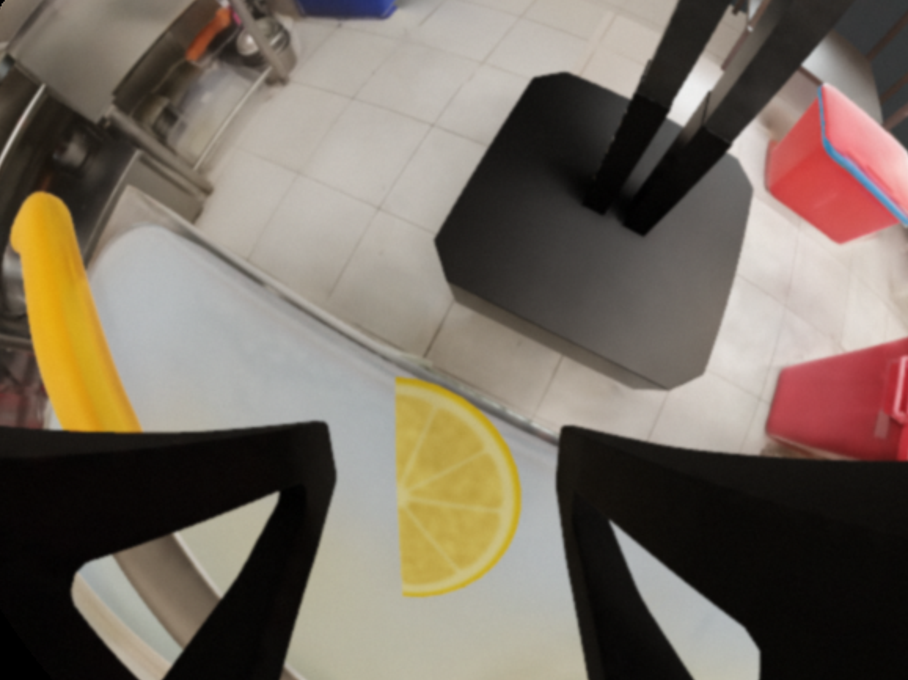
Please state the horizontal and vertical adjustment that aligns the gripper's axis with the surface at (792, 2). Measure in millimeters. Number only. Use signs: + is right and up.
[+283, +275]
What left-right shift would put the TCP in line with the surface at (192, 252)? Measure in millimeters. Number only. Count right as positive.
-83
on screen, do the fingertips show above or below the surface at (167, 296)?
below
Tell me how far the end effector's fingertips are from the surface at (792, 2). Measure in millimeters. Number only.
430
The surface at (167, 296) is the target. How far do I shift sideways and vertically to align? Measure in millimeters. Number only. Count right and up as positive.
[-90, +29]
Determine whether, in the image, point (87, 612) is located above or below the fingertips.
below
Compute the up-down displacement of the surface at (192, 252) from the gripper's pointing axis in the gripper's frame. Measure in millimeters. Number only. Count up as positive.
+42
